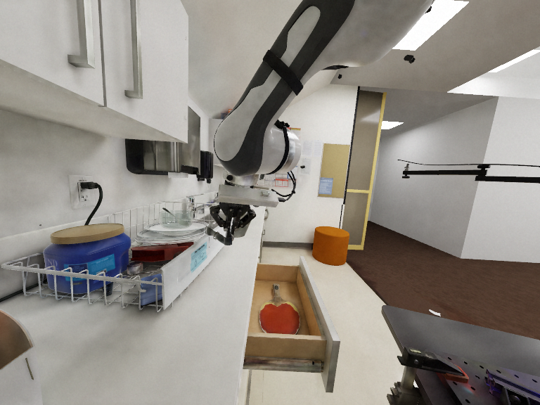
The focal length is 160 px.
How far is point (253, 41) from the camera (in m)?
1.110
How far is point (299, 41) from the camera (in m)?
0.184
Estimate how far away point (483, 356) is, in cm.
35.7
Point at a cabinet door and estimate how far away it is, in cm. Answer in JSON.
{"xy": [154, 84], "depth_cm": 46.2}
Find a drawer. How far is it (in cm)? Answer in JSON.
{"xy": [318, 333], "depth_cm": 47.5}
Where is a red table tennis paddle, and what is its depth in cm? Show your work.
Position in the image: (272, 322)
Edge pixels: (260, 309), (297, 309)
Apparent span = 297 - 260 = 37 px
Real span ~ 14.6 cm
Depth = focal length * real span / apparent span = 160 * 14.6 / 37 = 63.1 cm
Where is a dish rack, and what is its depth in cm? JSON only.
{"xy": [180, 270], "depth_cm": 42.7}
